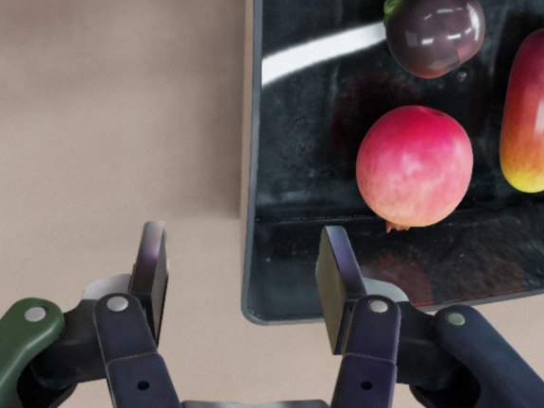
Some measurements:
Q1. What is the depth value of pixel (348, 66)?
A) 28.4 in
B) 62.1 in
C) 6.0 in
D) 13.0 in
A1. D

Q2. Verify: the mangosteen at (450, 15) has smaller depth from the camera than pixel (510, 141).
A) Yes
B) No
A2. A

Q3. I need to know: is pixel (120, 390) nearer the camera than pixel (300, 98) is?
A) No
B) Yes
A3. B

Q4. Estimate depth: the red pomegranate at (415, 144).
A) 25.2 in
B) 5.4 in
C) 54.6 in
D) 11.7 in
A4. D

